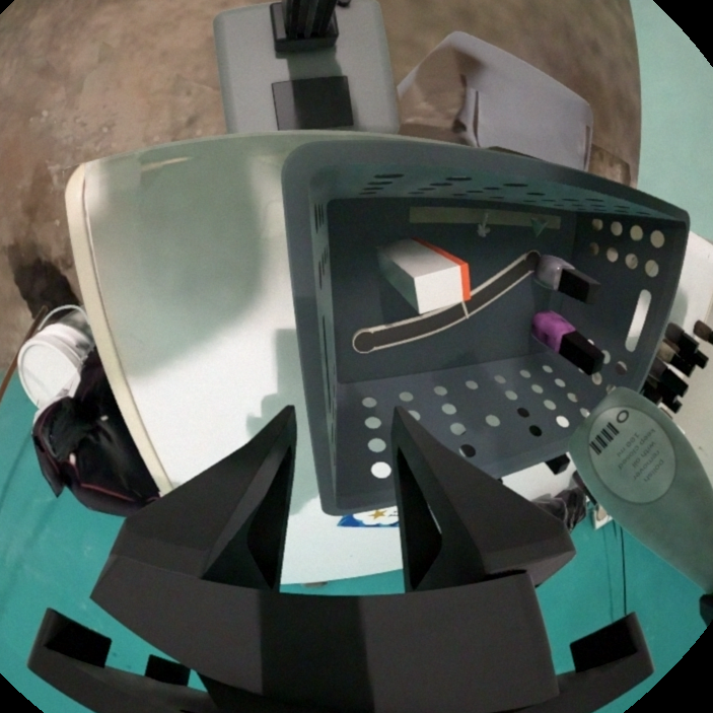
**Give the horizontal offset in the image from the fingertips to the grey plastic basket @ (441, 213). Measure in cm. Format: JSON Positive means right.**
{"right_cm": 6.8}

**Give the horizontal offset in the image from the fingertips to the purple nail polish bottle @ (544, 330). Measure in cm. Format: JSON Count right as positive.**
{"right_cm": 17.7}

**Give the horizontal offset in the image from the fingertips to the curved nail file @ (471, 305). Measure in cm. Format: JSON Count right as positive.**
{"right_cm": 10.2}

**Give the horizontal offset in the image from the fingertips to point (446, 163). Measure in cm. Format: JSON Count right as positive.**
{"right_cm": 3.4}

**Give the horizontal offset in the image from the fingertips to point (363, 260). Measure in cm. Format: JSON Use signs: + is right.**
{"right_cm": 1.3}

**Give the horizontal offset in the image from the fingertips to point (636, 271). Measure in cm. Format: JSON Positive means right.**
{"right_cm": 23.1}

